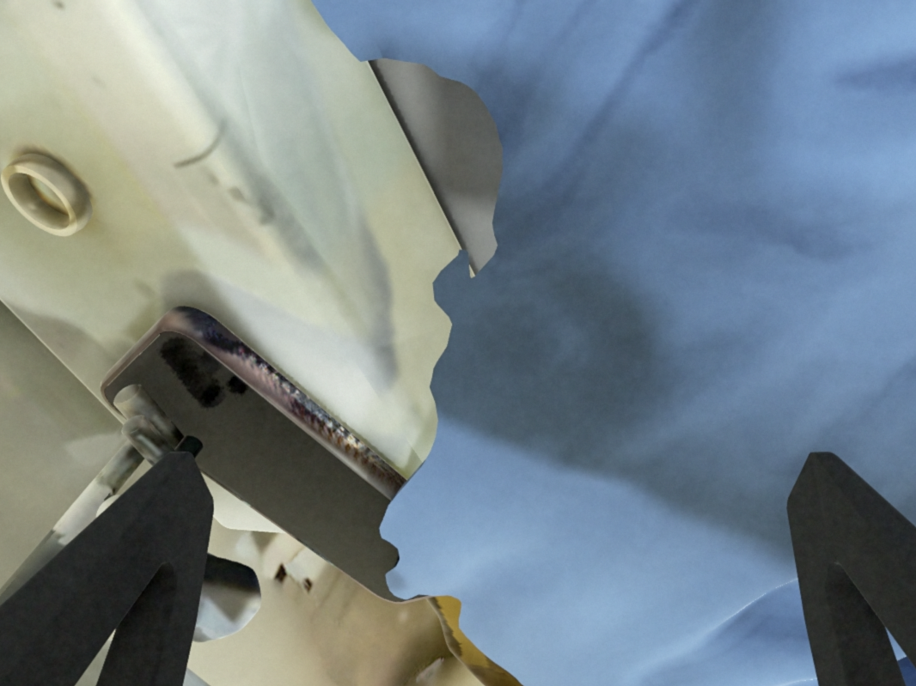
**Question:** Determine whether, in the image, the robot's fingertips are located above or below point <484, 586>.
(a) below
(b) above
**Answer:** b

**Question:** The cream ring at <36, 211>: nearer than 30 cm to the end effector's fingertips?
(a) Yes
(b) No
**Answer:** a

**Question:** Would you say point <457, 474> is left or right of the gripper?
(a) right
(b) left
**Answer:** b

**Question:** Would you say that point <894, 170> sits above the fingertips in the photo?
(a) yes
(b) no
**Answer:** a

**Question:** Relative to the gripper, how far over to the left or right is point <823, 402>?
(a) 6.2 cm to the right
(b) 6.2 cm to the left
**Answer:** a

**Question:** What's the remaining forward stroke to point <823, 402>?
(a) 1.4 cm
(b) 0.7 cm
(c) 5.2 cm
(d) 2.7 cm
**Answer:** d

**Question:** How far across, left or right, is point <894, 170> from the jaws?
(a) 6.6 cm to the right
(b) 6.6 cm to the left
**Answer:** a

